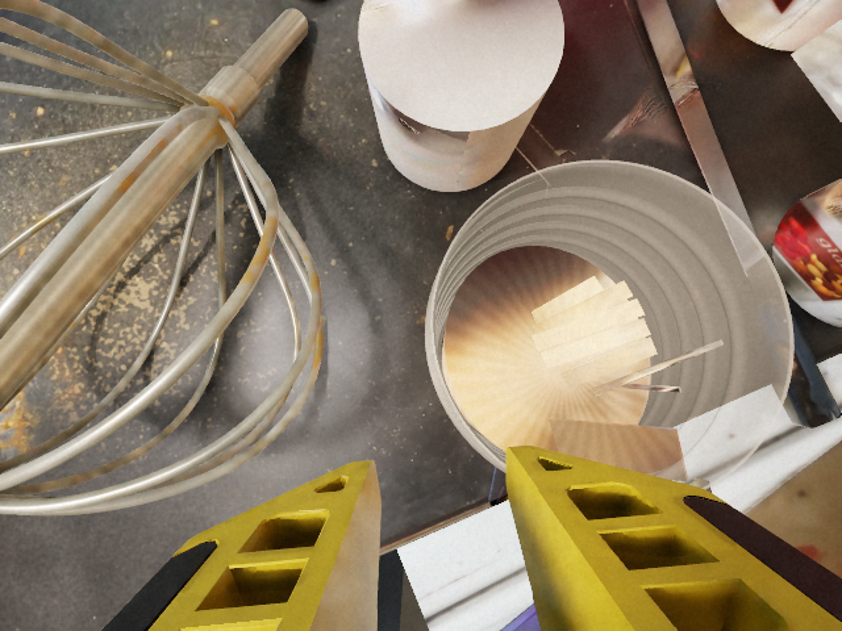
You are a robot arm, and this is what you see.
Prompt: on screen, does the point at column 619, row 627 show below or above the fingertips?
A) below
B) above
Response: A

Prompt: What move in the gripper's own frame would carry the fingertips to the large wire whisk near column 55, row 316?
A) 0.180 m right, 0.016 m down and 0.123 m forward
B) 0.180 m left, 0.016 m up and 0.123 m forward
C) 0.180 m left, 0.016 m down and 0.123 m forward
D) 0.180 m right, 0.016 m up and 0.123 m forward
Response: C

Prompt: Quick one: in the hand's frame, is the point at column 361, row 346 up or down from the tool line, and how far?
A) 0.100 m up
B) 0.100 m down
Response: B

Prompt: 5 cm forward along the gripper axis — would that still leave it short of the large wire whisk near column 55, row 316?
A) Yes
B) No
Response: A

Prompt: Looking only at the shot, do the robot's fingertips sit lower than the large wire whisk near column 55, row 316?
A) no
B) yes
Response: B

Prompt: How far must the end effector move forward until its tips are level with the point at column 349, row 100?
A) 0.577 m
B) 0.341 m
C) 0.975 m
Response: B

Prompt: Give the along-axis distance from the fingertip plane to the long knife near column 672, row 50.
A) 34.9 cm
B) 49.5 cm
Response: A

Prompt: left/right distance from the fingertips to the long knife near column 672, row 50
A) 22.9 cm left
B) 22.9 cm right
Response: B

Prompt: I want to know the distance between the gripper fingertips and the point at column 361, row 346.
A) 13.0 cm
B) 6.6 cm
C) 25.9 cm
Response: C

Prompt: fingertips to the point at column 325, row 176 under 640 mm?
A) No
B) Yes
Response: B

